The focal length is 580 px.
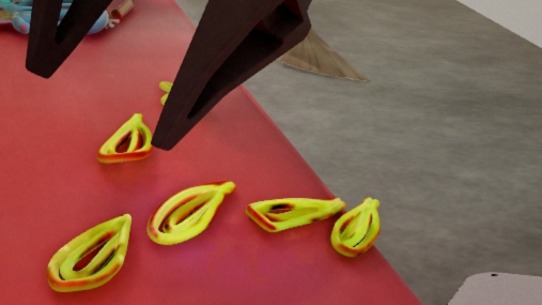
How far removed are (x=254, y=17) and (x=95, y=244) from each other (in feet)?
0.60

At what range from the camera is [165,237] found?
1.116 ft

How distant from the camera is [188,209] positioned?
1.209 feet

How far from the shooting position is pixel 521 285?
97.4 cm

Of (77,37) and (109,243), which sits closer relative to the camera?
(77,37)

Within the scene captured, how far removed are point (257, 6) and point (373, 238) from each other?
245 mm

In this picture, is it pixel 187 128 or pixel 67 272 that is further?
pixel 67 272

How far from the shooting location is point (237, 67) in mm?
227

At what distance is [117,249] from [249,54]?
14.8cm

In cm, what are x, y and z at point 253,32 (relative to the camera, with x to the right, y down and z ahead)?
(-0.7, -4.8, 23.3)

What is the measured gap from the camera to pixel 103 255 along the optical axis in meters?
0.31

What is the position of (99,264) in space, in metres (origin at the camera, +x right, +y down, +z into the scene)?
(-0.092, 0.060, 0.306)

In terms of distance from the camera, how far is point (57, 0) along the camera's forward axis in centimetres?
21.3

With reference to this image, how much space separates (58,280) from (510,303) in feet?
2.65

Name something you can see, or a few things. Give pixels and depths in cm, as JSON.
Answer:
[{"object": "blue handled scissors", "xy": [10, 16], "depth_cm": 52.2}]

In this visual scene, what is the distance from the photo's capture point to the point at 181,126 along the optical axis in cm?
21.4

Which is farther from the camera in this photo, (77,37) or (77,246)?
(77,246)

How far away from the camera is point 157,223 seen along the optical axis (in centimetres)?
34.5
